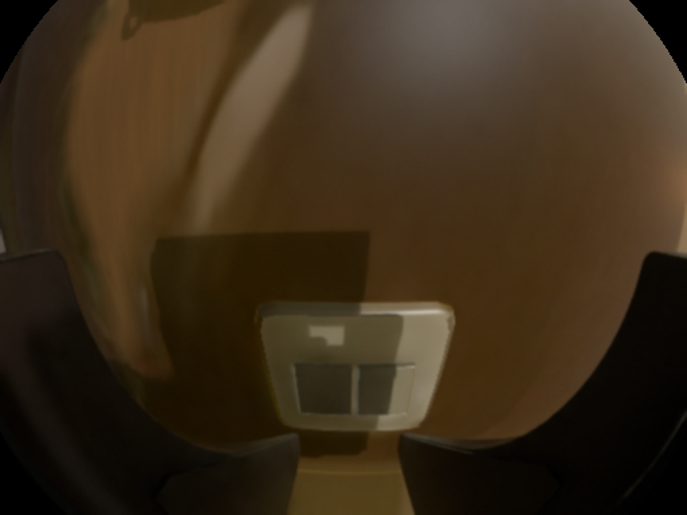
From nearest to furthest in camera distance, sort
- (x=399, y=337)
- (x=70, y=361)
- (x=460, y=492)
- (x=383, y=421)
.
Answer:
(x=70, y=361) → (x=460, y=492) → (x=399, y=337) → (x=383, y=421)

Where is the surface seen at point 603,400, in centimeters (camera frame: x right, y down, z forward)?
(2.8, 1.6, 1.6)

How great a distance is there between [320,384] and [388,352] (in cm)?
3.4

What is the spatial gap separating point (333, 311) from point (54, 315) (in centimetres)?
9.3

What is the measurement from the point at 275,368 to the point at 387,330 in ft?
0.179

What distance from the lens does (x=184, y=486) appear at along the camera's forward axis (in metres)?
0.022

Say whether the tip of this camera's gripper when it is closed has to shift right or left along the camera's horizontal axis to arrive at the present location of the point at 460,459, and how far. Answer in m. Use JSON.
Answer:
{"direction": "right", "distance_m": 0.024}

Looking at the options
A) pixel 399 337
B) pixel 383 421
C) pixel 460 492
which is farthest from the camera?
pixel 383 421

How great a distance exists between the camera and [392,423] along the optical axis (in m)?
0.126

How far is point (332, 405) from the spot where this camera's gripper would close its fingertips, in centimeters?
2.1

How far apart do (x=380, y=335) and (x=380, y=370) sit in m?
0.017

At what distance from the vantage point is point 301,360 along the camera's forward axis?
110 mm

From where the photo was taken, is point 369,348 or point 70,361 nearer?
point 70,361

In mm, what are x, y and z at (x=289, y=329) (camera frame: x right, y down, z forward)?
(-22, 29, 105)

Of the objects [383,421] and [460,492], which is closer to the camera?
[460,492]

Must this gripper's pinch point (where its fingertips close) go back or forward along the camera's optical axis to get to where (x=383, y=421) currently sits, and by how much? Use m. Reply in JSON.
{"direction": "forward", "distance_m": 0.030}

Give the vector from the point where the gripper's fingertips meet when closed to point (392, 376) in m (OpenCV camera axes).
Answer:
(0.019, -0.029, 0.011)

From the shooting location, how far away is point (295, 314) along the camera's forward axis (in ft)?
0.335

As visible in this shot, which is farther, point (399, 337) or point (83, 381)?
point (399, 337)

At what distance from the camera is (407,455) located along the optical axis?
7.9cm

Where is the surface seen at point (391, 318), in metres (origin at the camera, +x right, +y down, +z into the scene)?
(0.019, 0.024, 0.101)

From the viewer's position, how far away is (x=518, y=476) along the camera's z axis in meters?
0.024

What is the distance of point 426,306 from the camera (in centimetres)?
10.2

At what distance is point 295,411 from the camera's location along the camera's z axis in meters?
0.124

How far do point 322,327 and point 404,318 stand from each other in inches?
1.29

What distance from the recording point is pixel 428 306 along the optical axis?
0.334 ft
